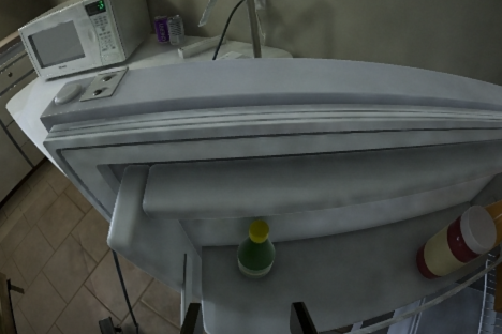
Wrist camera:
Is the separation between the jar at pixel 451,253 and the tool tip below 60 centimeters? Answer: Yes
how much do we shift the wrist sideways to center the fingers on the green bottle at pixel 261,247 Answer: Roughly 1.6 centimeters right.
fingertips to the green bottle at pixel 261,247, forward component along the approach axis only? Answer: About 10.4 centimeters along the axis.
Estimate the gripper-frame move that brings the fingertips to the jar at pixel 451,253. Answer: The fingertips will meet the jar at pixel 451,253 after a gripper-frame move of 26.6 centimeters right, 4.0 centimeters down and 8.4 centimeters forward.
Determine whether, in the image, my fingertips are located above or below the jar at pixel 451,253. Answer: In the image, the fingertips are below the jar at pixel 451,253.
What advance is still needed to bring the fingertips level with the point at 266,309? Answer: Looks like 13.5 centimeters.
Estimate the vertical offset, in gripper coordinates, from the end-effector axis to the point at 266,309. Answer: The TCP, moving up or down in gripper coordinates to center on the point at 266,309, needs to go 11.0 centimeters down.
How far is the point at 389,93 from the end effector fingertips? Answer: The fingertips are 16.8 centimeters from the point at 389,93.
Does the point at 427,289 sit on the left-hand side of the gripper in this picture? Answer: No
